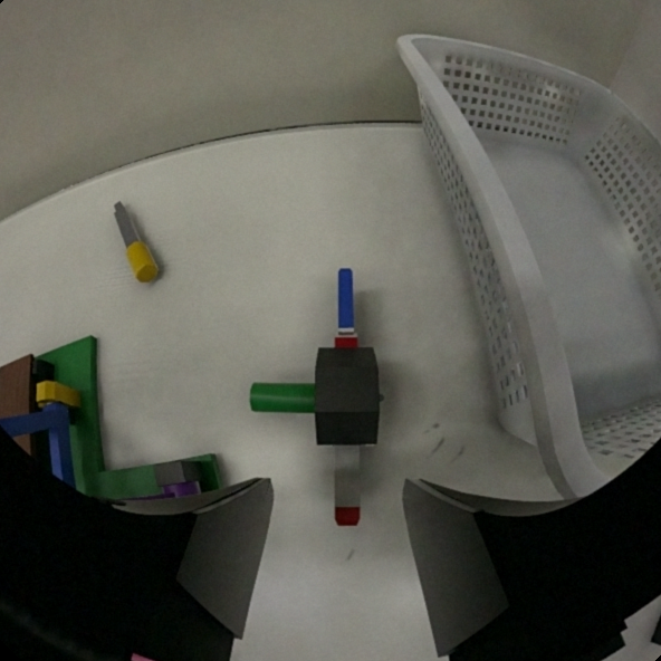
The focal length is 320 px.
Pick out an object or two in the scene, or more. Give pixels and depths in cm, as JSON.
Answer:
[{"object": "grey rod", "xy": [142, 271], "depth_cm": 20.5}, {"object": "block hub", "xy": [344, 516], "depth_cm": 13.2}, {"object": "black hexagonal block", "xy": [345, 390], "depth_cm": 13.7}, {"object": "plastic laundry basket", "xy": [585, 308], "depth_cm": 19.7}, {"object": "green cylinder", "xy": [274, 399], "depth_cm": 15.3}]

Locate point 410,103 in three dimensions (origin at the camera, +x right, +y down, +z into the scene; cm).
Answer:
(8.7, -25.1, 28.4)

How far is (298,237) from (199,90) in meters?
0.208

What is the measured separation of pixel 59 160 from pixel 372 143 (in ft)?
1.269

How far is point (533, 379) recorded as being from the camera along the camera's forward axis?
81mm

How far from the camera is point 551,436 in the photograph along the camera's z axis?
7.1cm

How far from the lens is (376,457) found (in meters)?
0.170

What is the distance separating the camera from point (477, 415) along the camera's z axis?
0.175 metres

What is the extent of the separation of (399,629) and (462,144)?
259 millimetres

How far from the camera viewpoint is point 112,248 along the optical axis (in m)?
0.236

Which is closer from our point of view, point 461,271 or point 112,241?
point 461,271

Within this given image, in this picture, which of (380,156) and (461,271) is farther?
(380,156)

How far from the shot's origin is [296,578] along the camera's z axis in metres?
0.143

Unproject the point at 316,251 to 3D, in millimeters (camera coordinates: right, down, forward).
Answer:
(-10, -56, 223)

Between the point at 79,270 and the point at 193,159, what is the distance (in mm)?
158

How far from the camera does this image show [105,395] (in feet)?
0.612

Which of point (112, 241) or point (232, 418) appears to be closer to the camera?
point (232, 418)

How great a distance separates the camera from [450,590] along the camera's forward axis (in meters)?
0.056
